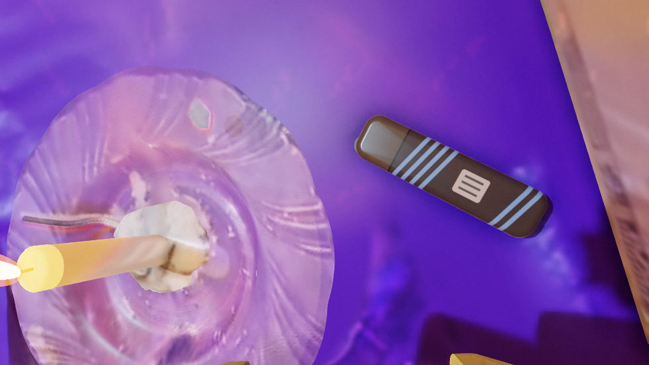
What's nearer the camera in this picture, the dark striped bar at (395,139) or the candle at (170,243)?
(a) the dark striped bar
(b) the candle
a
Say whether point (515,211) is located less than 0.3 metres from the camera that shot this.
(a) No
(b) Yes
b
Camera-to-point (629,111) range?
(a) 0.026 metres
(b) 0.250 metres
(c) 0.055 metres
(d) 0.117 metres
d
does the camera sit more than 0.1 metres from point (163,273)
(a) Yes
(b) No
a
